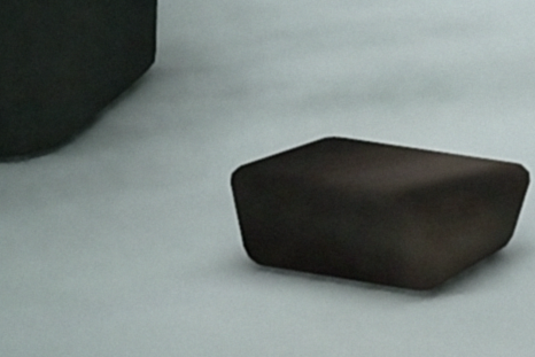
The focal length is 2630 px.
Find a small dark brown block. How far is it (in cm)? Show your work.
Pixel: (374, 189)
Edge pixels: (232, 192), (513, 233)
Apparent size = √((513 - 232)² + (233 - 192)²) = 284 px
Actual size ≈ 7.3 cm
Depth = focal length × actual size / apparent size = 2630 × 7.3 / 284 = 67.6 cm
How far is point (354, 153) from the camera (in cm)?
68.6
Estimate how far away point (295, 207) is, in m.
0.66
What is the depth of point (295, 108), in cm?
81.9
